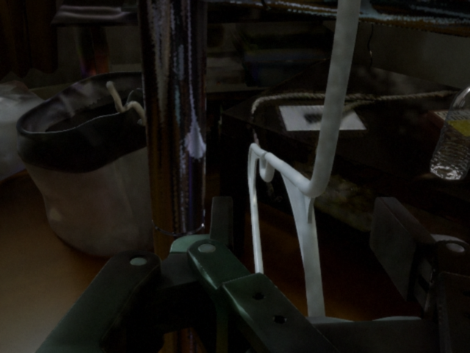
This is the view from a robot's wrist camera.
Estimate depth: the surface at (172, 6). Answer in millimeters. 155 mm
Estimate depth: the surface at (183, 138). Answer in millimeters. 184 mm
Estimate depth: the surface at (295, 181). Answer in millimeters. 191 mm
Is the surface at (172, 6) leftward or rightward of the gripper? left
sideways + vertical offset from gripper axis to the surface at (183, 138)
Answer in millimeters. 47 mm to the left, then 26 mm up
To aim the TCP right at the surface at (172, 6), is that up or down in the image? up
